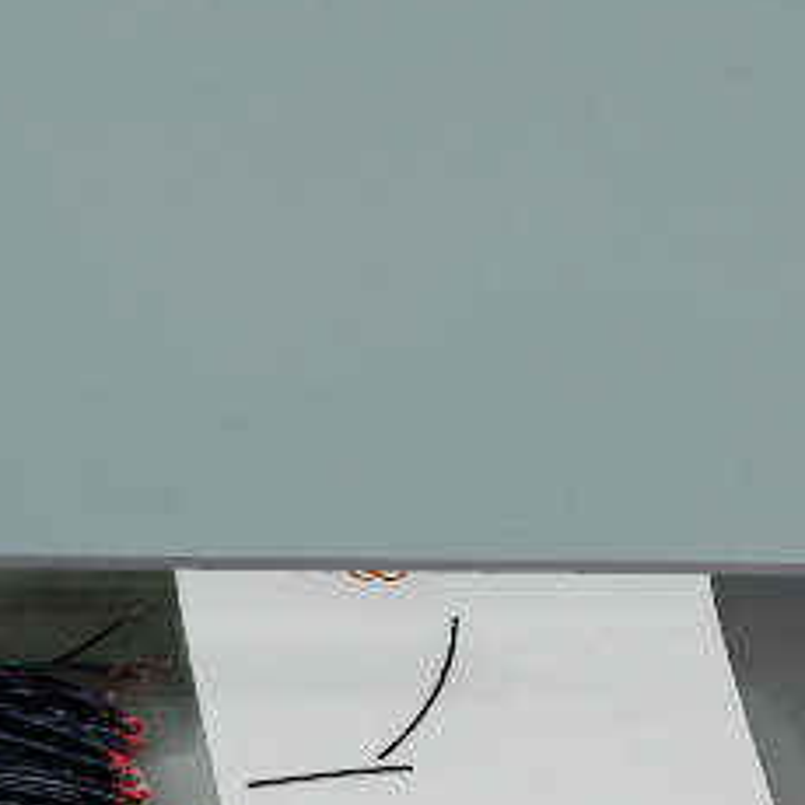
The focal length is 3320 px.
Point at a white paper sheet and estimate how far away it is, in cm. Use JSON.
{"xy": [582, 729], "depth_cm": 176.3}
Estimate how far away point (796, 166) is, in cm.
120.3
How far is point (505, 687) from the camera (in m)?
1.767
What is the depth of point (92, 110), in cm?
113.1
